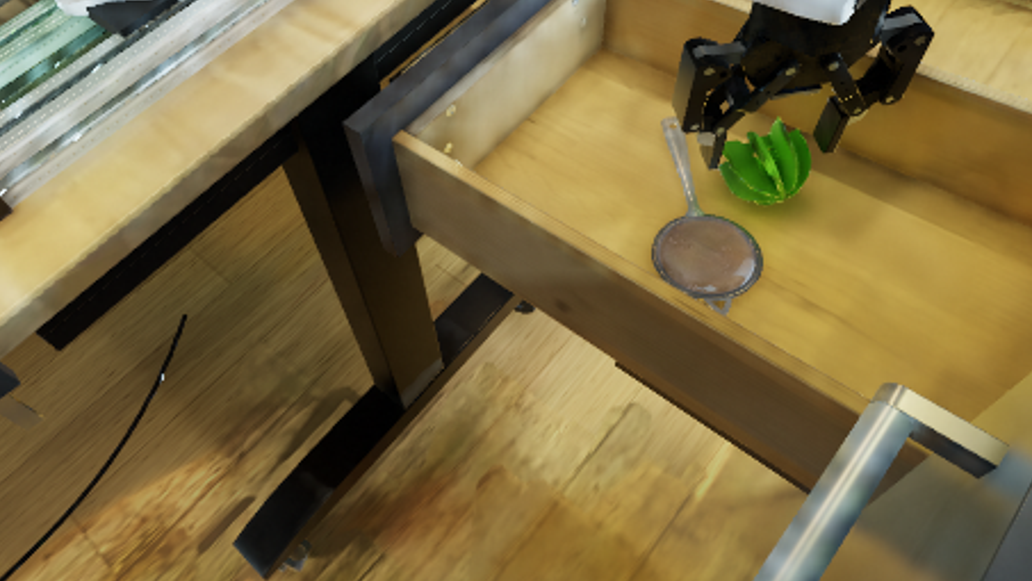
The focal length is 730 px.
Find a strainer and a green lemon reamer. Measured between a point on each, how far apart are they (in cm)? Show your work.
Strainer: at (691, 267), depth ~ 51.4 cm
Green lemon reamer: at (784, 162), depth ~ 51.9 cm
Gap across the image ~ 10.2 cm
Depth gap = 51.9 - 51.4 = 0.5 cm
Straight-line distance = sqrt(gap across the image**2 + depth gap**2) = sqrt(10.2**2 + 0.5**2) = 10.2 cm
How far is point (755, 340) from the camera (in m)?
0.396
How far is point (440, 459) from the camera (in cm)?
109.6
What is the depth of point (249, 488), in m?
1.112
